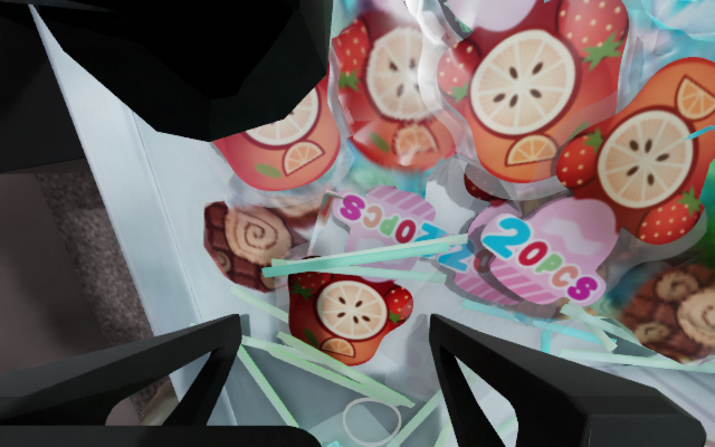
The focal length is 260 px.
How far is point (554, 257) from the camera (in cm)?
9.9
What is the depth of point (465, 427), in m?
0.085
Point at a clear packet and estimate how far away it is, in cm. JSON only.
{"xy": [620, 191], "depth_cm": 9.0}
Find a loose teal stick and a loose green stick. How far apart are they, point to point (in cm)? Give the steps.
Loose teal stick: pixel (411, 253), depth ≈ 10.6 cm
Loose green stick: pixel (261, 380), depth ≈ 13.8 cm
Difference across the image ≈ 10.2 cm
Depth difference = 13.8 - 10.6 = 3.2 cm
Total distance = √(difference across the image² + depth difference²) = √(10.2² + 3.2²) = 10.7 cm
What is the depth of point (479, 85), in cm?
8.9
